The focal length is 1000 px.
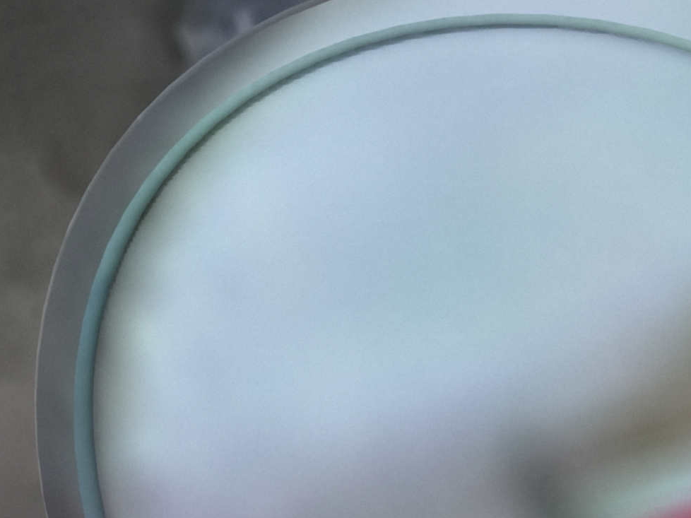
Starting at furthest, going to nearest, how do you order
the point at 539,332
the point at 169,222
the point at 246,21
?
the point at 246,21
the point at 169,222
the point at 539,332

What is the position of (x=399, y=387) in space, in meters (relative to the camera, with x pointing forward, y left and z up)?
(0.284, -0.015, -0.037)

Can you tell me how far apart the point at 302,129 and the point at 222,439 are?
0.315 feet

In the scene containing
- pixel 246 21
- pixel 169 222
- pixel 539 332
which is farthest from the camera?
pixel 246 21

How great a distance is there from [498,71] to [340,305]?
7.9 cm

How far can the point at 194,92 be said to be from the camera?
28.6 centimetres

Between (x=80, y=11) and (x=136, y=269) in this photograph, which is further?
(x=80, y=11)

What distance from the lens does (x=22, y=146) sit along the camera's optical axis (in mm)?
558

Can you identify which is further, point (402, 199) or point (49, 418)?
point (49, 418)

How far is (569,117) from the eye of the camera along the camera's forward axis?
26.4cm

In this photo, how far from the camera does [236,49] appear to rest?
0.281 metres

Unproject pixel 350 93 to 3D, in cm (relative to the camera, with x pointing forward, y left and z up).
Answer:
(28.1, -0.1, 4.6)

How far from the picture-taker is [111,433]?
312mm

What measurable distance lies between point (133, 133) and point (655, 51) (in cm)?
14.6

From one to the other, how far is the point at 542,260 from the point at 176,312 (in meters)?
0.111

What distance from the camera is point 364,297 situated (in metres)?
0.285

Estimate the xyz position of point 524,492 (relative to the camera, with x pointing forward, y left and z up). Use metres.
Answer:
(0.276, -0.049, -0.065)

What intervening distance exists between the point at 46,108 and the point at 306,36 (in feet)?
1.048

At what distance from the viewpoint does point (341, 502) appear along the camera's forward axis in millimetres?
292

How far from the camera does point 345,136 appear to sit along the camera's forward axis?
28.3cm

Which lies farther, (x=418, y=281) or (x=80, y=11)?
(x=80, y=11)

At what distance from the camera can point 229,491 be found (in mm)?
301
